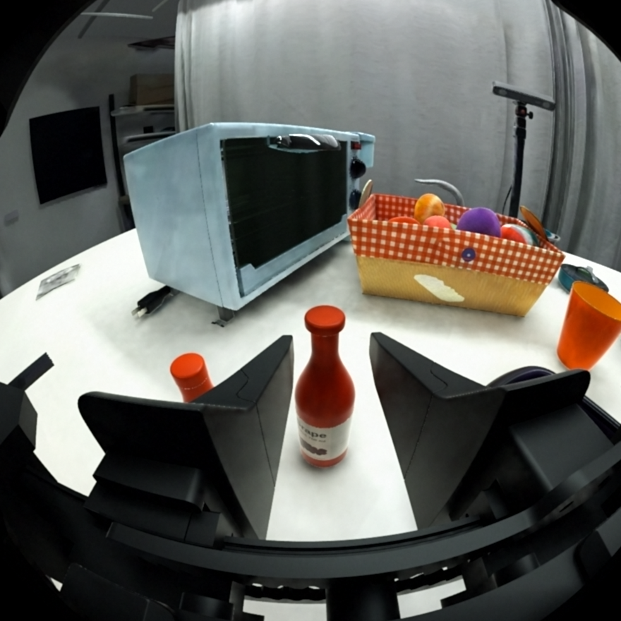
how far away is the light blue toaster oven at (300,186) from the camera in this shot
Answer in a sentence.
It's roughly 11.7 in from the lens.
Camera-to-spot at pixel (509,115) range? Answer in a sentence.
It's 26.8 in away.
Range to the orange cup at (594,323)? Answer in a sentence.
It's roughly 6.2 in from the lens.
Need depth of the spot at pixel (375,132) from the camera. Answer in a sentence.
I'd say 39.9 in.
Which of the red checkered basket at (385,267) and the red bottle at (330,421) is at the front, depth-wise? Answer in a sentence.
The red bottle is in front.
The red checkered basket at (385,267) and the spot at pixel (253,526): distance? Answer in a sentence.
My estimate is 11.3 in.
The spot at pixel (470,565) or the spot at pixel (450,124): which one is nearer the camera? Answer in a sentence.
That's the spot at pixel (470,565).
